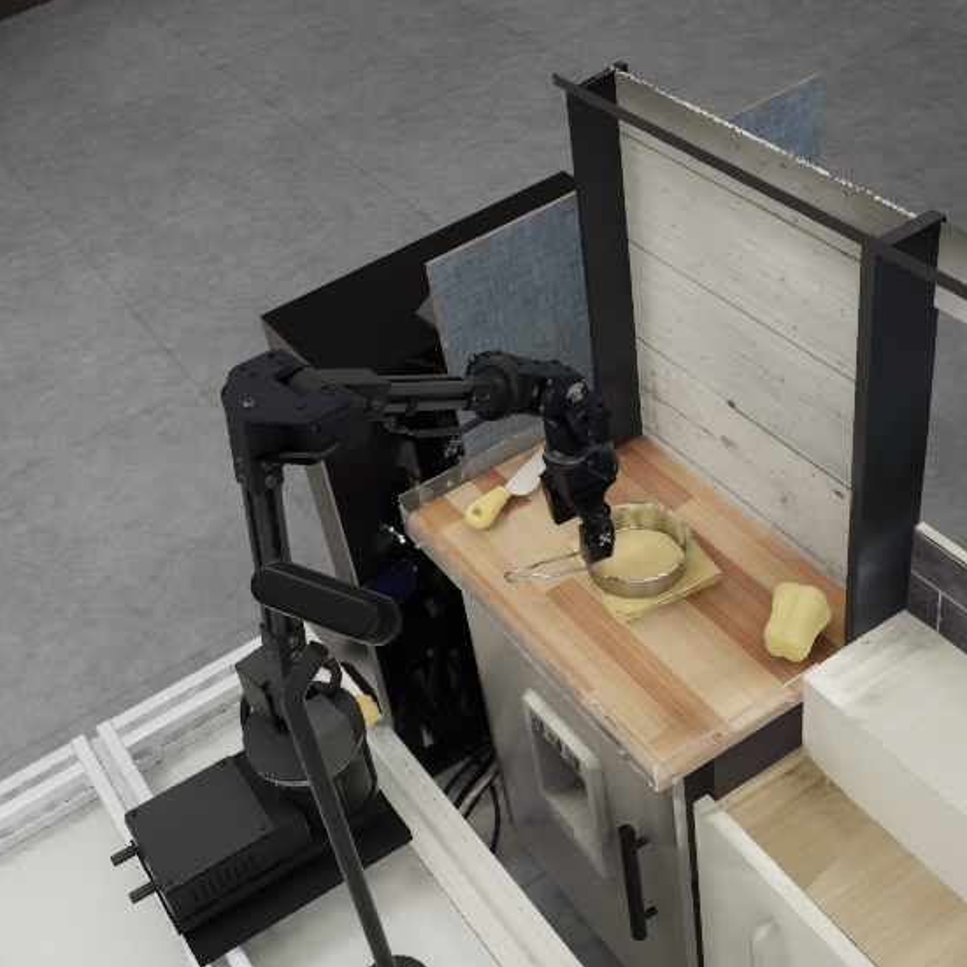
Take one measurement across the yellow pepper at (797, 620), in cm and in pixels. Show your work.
Actual size: about 6.4 cm
Endpoints: (788, 659), (807, 584)
Size in pixels = sqrt((807 - 788)^2 + (659 - 584)^2) = 77 px
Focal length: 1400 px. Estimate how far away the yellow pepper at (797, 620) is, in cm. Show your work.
Distance from the camera = focal length * actual size / size in pixels = 1400 * 6.4 / 77 = 116.4 cm
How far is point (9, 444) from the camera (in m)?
2.515
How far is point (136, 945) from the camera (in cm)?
113.4
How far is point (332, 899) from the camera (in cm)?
113.2
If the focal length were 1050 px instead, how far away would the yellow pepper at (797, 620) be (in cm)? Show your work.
Distance from the camera = focal length * actual size / size in pixels = 1050 * 6.4 / 77 = 87.3 cm
